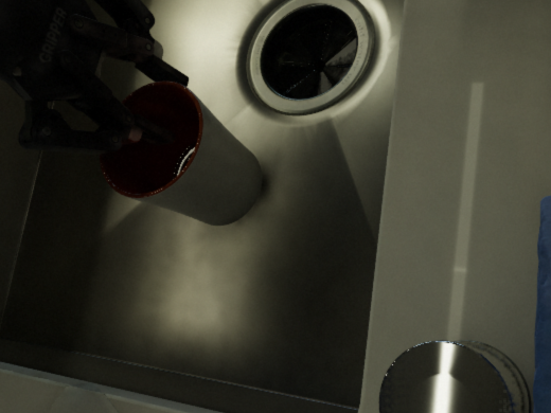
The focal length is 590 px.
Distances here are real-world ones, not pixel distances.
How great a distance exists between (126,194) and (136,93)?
78 millimetres

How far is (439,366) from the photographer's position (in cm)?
17.9

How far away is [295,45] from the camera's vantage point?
21.48 inches

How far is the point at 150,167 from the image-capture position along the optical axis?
472 millimetres

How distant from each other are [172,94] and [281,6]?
0.527 feet

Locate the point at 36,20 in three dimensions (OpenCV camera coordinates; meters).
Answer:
(-0.136, -0.106, 0.335)

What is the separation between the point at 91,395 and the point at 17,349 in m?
0.22

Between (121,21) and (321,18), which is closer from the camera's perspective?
(121,21)

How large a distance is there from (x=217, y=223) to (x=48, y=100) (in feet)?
0.55

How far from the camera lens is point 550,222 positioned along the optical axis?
0.521 feet

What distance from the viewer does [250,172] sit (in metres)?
0.47

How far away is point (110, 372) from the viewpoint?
0.42 meters

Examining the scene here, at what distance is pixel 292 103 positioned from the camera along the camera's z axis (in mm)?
502

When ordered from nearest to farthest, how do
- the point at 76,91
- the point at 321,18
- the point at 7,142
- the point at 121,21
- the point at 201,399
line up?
the point at 201,399 < the point at 76,91 < the point at 121,21 < the point at 321,18 < the point at 7,142

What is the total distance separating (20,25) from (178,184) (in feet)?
0.44

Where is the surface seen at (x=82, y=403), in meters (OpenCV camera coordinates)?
(-0.098, 0.100, 0.301)

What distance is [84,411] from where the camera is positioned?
29.9 centimetres

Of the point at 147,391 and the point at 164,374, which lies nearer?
the point at 147,391

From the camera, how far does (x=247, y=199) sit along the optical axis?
474mm

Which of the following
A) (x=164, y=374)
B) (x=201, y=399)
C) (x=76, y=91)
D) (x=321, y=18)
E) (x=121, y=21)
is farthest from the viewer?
(x=321, y=18)

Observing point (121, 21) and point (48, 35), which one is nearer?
point (48, 35)

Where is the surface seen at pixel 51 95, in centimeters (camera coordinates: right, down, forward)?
(-14.0, -6.9, 37.0)

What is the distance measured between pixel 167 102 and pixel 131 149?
4.7cm
